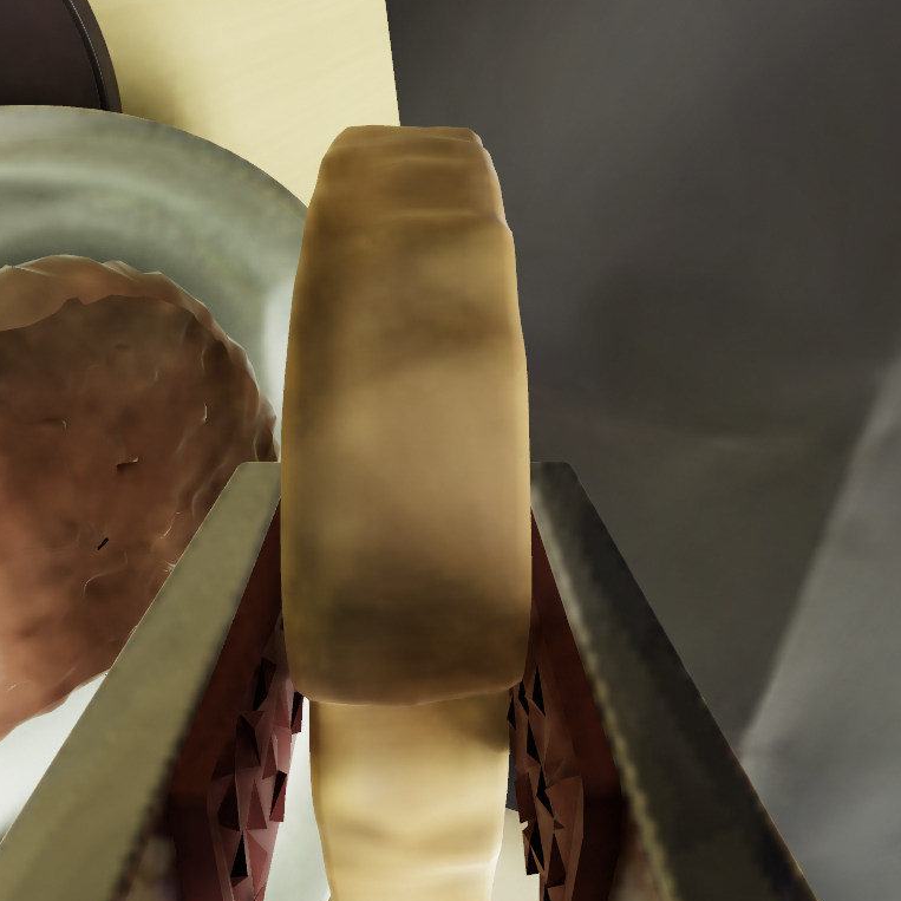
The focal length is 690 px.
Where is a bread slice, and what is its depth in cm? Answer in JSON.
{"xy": [393, 490], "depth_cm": 4.5}
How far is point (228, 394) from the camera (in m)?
0.139
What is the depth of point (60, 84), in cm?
11.3
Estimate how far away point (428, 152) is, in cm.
6.8
